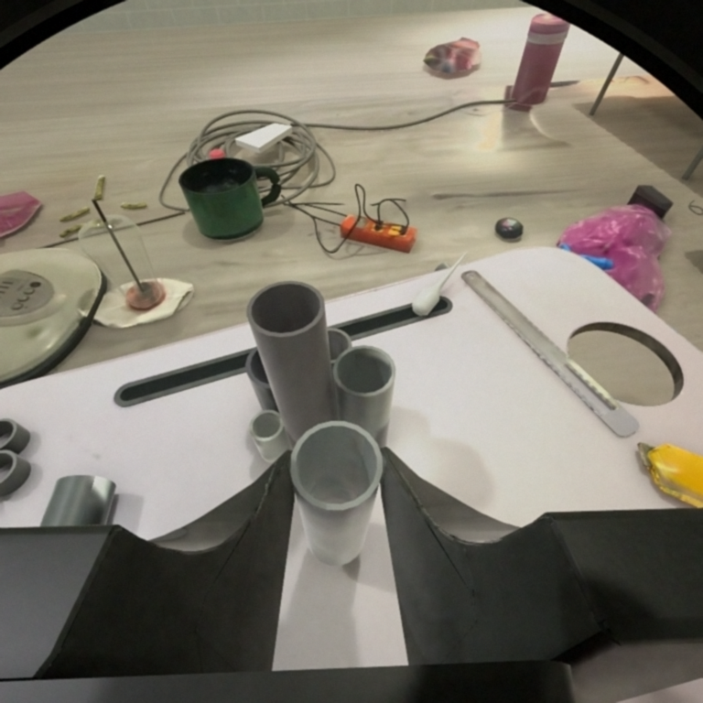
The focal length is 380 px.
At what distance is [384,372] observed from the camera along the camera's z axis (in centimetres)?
21.5

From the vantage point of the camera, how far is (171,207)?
3.028ft

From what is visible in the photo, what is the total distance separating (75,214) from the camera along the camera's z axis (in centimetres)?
90.9

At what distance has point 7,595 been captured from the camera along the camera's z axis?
32 mm

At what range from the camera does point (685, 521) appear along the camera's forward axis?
0.117ft

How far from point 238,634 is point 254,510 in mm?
23

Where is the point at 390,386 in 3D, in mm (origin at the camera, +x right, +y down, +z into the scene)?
(20, 18, 194)

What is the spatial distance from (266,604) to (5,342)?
2.409ft

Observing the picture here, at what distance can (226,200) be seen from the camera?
765 millimetres

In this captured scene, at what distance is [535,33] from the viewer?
1151 millimetres

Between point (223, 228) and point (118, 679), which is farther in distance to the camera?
point (223, 228)

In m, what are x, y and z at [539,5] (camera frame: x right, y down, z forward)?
(0.006, -0.011, 0.013)

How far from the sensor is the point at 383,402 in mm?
200

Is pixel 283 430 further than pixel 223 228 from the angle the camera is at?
No

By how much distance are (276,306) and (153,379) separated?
0.596 feet

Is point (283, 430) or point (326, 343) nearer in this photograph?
point (326, 343)

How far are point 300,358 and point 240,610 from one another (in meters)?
0.099
